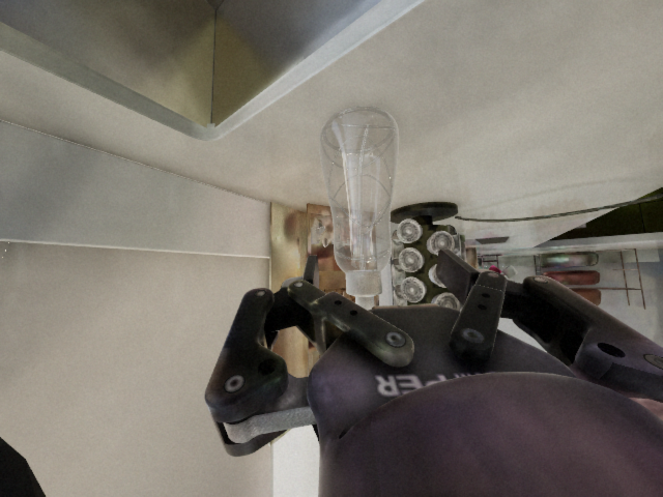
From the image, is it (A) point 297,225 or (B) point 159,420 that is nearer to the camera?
(B) point 159,420

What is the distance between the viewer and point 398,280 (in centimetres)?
48.0

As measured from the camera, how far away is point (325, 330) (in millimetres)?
94

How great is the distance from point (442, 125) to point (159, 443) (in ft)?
1.582

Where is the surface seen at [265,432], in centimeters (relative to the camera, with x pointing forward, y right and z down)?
(6.7, -2.0, 5.6)

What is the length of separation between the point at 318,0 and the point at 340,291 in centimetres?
41.1

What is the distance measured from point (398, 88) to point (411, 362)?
18.6 centimetres

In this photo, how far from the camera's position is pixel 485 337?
7.0 centimetres

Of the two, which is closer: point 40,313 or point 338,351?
point 338,351

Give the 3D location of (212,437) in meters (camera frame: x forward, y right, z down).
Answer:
(0.323, -0.174, 0.277)

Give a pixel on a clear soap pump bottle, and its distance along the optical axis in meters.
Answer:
(369, 149), 0.172 meters

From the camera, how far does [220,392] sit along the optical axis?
62 mm

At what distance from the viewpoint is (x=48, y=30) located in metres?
0.143

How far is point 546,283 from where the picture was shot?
104 mm

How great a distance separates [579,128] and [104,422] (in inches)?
22.72

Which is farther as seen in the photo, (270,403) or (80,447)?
(80,447)

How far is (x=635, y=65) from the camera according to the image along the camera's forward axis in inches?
5.99

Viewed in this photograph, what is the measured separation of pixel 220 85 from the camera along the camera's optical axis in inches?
8.84
